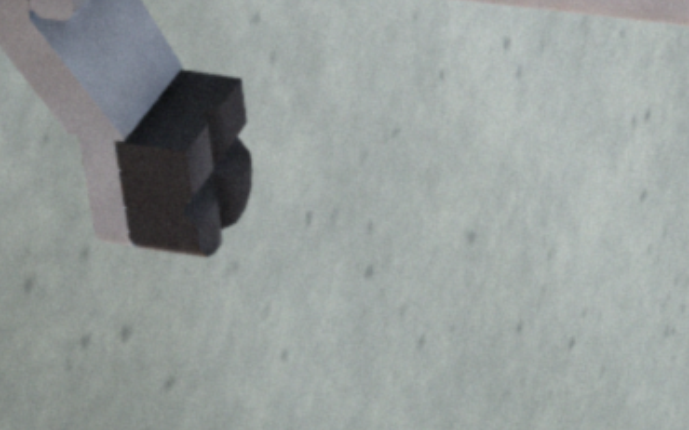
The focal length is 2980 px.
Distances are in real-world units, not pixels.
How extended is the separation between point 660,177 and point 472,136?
265 mm

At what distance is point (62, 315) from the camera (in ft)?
4.054

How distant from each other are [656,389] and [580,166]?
220mm

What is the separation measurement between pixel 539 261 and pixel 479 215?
89mm

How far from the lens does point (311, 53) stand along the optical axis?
54.32 inches

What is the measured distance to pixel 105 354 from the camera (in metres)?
1.270

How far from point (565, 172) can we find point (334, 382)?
25.7cm

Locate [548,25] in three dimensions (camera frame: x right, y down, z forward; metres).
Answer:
(0.110, -0.102, 1.601)

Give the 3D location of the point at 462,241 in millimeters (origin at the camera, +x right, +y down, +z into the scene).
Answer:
(62, 14, 1556)

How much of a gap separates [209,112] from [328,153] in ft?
3.425

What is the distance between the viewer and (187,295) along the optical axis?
1321mm

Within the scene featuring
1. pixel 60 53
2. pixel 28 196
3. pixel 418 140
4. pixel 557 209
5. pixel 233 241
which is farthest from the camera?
pixel 557 209

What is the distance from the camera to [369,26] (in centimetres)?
142.4

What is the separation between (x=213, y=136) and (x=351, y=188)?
1068 millimetres

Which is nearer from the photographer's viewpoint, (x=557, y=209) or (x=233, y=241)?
(x=233, y=241)

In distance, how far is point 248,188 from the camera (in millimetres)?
380

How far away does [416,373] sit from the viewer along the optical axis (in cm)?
153.6

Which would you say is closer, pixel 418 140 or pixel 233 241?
pixel 233 241

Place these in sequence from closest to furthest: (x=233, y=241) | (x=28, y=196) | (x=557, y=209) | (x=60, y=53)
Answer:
(x=60, y=53) → (x=28, y=196) → (x=233, y=241) → (x=557, y=209)

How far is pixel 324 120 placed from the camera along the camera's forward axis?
1.402 m

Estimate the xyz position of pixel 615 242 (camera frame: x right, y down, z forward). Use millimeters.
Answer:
(158, 16, 1736)

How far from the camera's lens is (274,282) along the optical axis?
1.388 meters

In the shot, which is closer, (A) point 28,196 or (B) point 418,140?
(A) point 28,196
